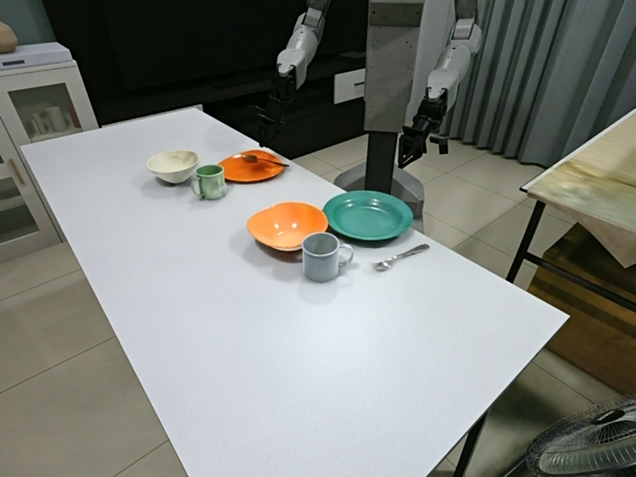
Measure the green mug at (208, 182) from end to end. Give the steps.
Actual span ~ 11.4 cm
Edges: (208, 164), (208, 199)
Span in the image = 199 - 164 = 35 px
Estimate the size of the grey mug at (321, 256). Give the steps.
Actual span ~ 12.0 cm
Edges: (303, 258), (353, 254)
Span in the image = sqrt((353 - 303)**2 + (258 - 254)**2) = 50 px
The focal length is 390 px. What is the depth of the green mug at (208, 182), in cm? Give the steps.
Distance from the camera = focal length * actual span / span in the image = 390 * 11.4 / 35 = 127.0 cm
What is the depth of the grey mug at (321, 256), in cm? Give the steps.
Distance from the camera = focal length * actual span / span in the image = 390 * 12.0 / 50 = 93.6 cm
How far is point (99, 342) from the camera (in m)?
1.683
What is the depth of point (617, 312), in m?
1.369
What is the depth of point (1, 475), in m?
1.254
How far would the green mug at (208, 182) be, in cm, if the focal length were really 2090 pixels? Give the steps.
Distance from the camera = focal length * actual span / span in the image = 2090 * 11.4 / 35 = 680.7 cm
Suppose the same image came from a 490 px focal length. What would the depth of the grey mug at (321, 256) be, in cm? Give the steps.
Distance from the camera = focal length * actual span / span in the image = 490 * 12.0 / 50 = 117.6 cm
